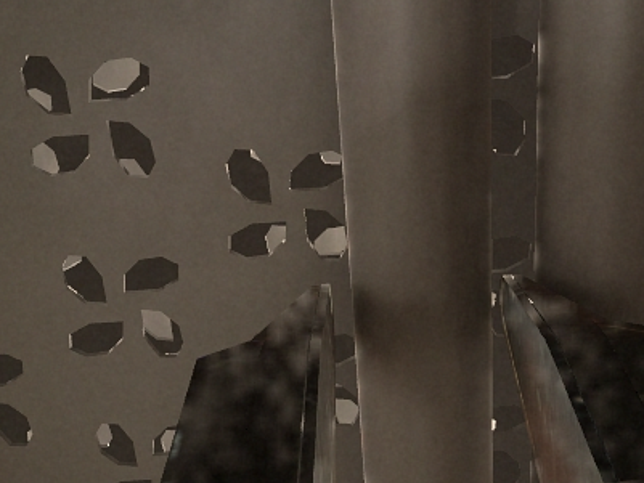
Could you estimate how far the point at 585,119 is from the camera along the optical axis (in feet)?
0.394

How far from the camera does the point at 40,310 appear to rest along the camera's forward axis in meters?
0.152

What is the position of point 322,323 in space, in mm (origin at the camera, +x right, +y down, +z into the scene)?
(0, 9, 116)

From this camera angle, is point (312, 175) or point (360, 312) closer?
point (360, 312)

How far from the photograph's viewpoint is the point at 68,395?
0.518 feet

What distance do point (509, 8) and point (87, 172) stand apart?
2.36 inches

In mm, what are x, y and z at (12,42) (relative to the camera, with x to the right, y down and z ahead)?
(-39, -25, 135)

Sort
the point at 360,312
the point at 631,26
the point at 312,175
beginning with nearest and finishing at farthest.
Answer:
the point at 631,26, the point at 360,312, the point at 312,175

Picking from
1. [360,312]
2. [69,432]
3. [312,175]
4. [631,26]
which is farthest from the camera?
[312,175]

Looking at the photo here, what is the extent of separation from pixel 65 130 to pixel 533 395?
0.231 feet

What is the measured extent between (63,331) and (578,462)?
0.088 metres

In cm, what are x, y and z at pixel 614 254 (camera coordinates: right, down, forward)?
(3.6, 0.2, 12.6)

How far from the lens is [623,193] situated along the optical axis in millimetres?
122

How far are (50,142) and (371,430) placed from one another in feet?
0.259

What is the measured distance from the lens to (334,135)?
14.0cm

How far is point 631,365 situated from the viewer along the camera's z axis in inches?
3.79

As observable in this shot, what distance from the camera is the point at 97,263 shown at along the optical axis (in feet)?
0.487

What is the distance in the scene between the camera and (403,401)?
0.446 feet

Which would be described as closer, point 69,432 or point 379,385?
point 379,385

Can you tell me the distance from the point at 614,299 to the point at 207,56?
6.0 cm

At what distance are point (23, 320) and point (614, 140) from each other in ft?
0.284

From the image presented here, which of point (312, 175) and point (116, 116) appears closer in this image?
point (116, 116)

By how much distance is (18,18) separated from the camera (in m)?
0.134
